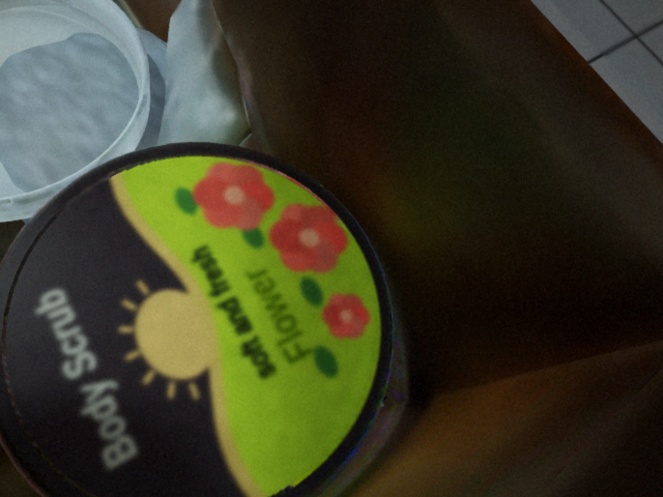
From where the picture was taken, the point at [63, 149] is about 16 cm away.
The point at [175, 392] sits 10 cm from the camera.
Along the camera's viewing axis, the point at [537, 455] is 7 cm out.
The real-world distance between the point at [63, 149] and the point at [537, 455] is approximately 16 cm.
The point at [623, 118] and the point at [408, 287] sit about 7 cm from each other.
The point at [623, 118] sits 8 cm from the camera.
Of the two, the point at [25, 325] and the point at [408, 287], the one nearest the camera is the point at [25, 325].
